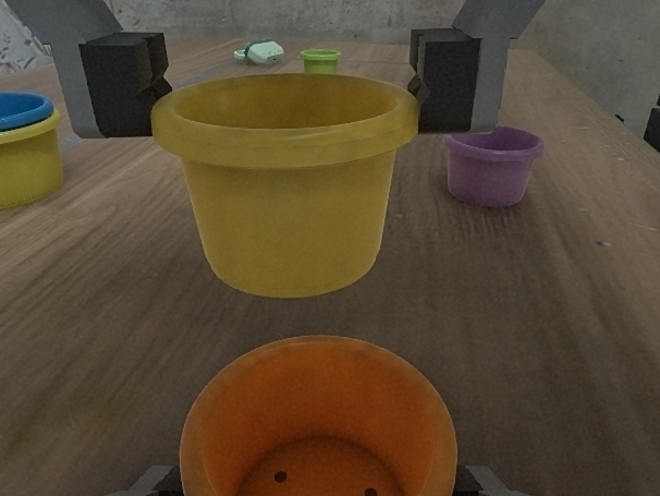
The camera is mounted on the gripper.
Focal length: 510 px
| range to the purple cup at (483,180) | 29.5 cm |
| the spot at pixel (514,305) depth | 21.7 cm |
| farther item, the blue cup at (21,116) vs the small yellow cup at (309,225) | The blue cup |
| distance from camera to the spot at pixel (219,28) | 98.5 cm |
| the spot at pixel (13,378) depth estimate | 17.6 cm |
| lens-to-spot at pixel (293,141) distance | 7.7 cm |
